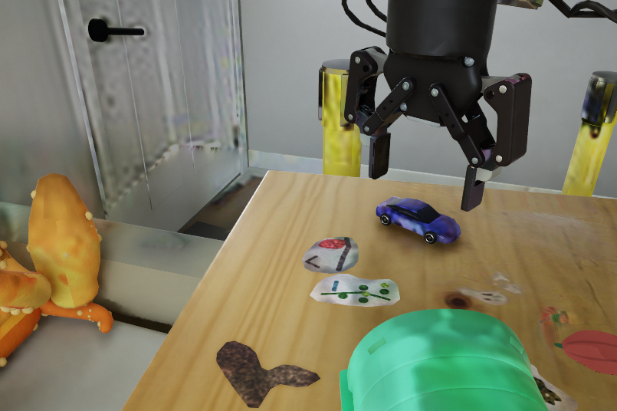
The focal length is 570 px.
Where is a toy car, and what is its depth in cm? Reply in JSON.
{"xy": [423, 224], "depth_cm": 47.5}
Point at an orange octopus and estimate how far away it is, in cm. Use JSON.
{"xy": [54, 247], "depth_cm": 113.7}
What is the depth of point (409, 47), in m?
0.39
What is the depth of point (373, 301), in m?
0.41
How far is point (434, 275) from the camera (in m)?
0.43
